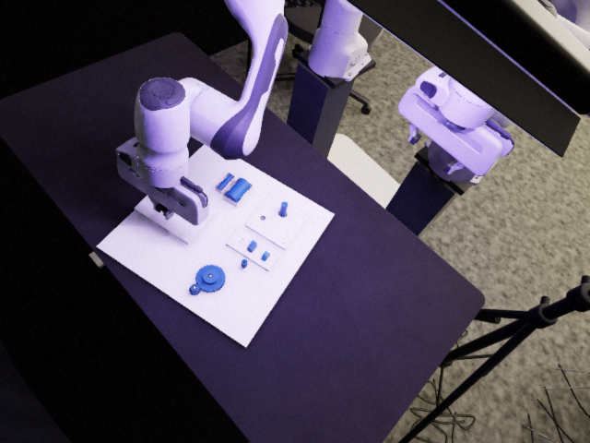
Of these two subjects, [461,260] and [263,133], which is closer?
[263,133]

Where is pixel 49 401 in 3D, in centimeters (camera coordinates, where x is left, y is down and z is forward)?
(82.1, 59.9, 130.3)

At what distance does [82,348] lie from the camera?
1.397 meters

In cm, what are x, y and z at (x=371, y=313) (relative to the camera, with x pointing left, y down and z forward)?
(-16.9, 20.1, 85.6)

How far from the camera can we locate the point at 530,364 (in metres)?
1.649

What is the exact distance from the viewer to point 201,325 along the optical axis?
0.786 metres

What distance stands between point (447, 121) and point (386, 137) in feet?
5.286

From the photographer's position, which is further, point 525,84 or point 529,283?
point 529,283

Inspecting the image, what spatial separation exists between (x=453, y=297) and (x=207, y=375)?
0.571 metres

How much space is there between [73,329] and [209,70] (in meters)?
1.043

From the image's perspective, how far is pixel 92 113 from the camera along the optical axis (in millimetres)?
1018

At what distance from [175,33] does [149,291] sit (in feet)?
2.810

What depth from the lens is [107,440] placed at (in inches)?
50.08

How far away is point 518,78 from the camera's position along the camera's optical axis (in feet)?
1.257

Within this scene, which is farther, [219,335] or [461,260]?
[461,260]

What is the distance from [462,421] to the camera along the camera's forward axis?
147.8 centimetres

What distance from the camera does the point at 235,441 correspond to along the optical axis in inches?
52.17

